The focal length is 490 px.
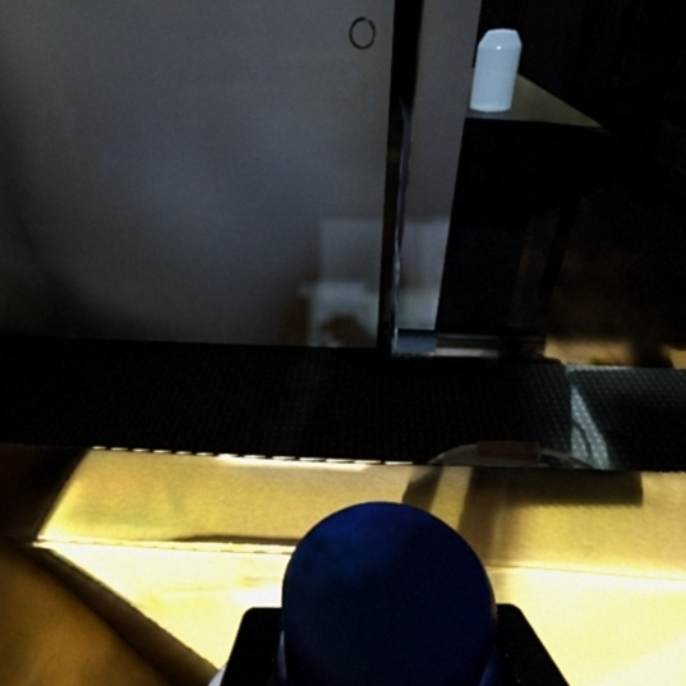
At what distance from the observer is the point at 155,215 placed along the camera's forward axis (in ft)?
5.069

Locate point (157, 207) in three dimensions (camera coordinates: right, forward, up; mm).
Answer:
(-571, 1531, 412)

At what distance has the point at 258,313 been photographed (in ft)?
5.655

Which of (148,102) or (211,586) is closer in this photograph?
(211,586)

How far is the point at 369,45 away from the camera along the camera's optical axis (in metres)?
1.264

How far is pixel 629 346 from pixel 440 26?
123.5 centimetres

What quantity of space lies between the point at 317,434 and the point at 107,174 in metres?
0.995

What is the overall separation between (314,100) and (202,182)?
0.406 m

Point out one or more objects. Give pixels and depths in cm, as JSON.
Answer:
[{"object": "white cylindrical container", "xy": [501, 86], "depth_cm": 149.3}]

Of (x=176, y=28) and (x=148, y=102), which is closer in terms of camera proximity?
(x=176, y=28)

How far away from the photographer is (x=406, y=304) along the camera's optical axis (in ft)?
5.407

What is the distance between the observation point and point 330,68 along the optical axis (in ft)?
4.256

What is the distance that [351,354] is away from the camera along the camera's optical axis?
5.723 ft

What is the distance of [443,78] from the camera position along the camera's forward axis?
4.175 ft

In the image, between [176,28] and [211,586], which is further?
[176,28]

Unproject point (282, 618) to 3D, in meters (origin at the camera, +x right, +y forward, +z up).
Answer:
(-0.008, 0.064, -0.038)

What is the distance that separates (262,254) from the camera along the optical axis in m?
1.598

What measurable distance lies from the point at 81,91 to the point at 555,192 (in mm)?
1547
